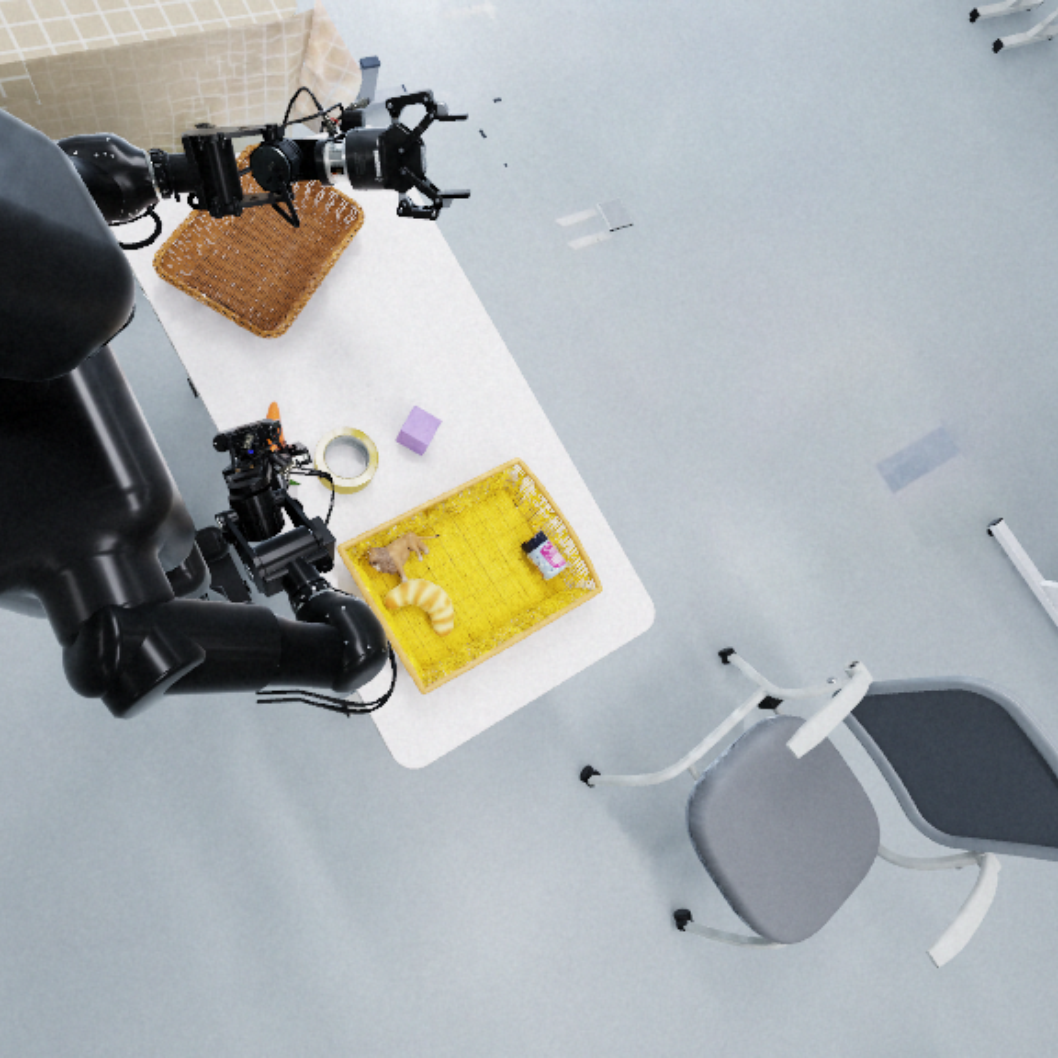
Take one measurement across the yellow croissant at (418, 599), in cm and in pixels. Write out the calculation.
True span ~ 11.2 cm
Edge pixels: (396, 587), (453, 618)
Span in the image = sqrt((453 - 396)**2 + (618 - 587)**2) = 65 px
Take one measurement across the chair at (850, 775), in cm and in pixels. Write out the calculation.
True span ~ 60.4 cm
Edge pixels: (837, 909), (862, 663)
Span in the image = sqrt((862 - 837)**2 + (909 - 663)**2) = 247 px
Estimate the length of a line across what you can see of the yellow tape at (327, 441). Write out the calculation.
True span ~ 11.6 cm
Edge pixels: (326, 433), (368, 483)
Span in the image = sqrt((368 - 326)**2 + (483 - 433)**2) = 65 px
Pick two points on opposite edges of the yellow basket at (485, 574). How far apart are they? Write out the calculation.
True span ~ 29.0 cm
Edge pixels: (431, 498), (515, 644)
Span in the image = sqrt((515 - 431)**2 + (644 - 498)**2) = 168 px
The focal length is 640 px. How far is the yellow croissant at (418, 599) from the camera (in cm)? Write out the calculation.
Distance = focal length * true span / span in the image = 640 * 11.2 / 65 = 110.3 cm
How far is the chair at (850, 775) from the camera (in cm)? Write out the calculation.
Distance = focal length * true span / span in the image = 640 * 60.4 / 247 = 156.5 cm
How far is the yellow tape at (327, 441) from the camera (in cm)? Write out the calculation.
Distance = focal length * true span / span in the image = 640 * 11.6 / 65 = 114.2 cm
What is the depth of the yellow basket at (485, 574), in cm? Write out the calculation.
Distance = focal length * true span / span in the image = 640 * 29.0 / 168 = 110.5 cm
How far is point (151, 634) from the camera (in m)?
0.541
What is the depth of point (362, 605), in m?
0.761
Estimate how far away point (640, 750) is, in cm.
198.4
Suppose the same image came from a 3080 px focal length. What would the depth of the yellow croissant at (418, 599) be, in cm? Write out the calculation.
Distance = focal length * true span / span in the image = 3080 * 11.2 / 65 = 530.7 cm
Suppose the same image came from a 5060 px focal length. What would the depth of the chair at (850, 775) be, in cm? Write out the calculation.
Distance = focal length * true span / span in the image = 5060 * 60.4 / 247 = 1237.3 cm
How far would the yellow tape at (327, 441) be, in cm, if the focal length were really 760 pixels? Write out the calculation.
Distance = focal length * true span / span in the image = 760 * 11.6 / 65 = 135.6 cm
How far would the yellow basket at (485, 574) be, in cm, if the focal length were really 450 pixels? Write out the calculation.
Distance = focal length * true span / span in the image = 450 * 29.0 / 168 = 77.7 cm
